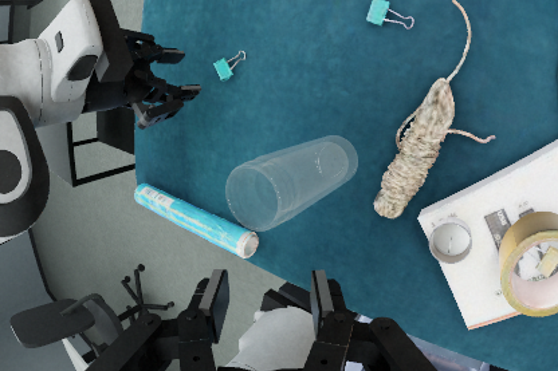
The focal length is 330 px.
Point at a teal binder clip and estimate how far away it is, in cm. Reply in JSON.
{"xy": [380, 6], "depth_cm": 33.7}
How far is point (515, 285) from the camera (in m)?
0.282
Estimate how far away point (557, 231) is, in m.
0.230
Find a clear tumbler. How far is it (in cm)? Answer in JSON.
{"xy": [279, 192], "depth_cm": 26.6}
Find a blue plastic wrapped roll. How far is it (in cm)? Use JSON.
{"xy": [209, 231], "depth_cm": 53.9}
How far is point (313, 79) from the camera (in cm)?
42.0
